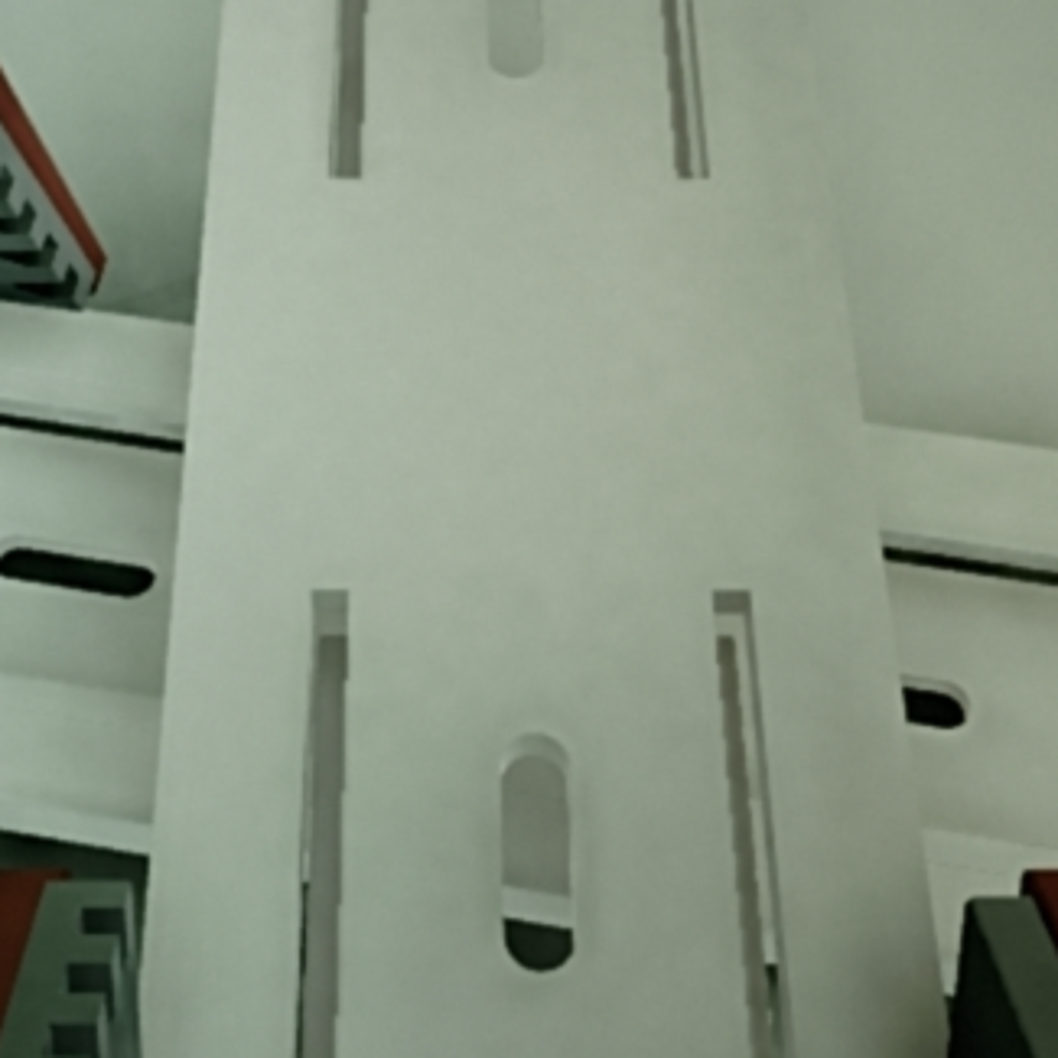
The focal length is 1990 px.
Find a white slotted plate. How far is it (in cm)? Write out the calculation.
Position in the image: (525, 327)
Opposite edges: (175, 568), (884, 568)
Size in the image = 884 - 175 = 709 px
Actual size ≈ 4.1 cm
Distance = focal length · actual size / size in the image = 1990 · 4.1 / 709 = 11.5 cm
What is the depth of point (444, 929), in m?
0.102
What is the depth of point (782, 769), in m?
0.107
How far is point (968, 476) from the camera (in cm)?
14.9
